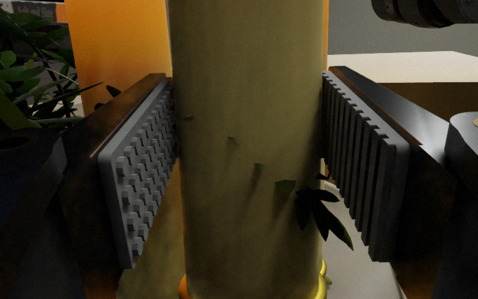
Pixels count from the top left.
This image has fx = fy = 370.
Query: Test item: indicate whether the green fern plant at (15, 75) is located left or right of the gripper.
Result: Easy: left.
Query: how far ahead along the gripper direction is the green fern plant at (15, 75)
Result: 6.2 cm from the fingertips.
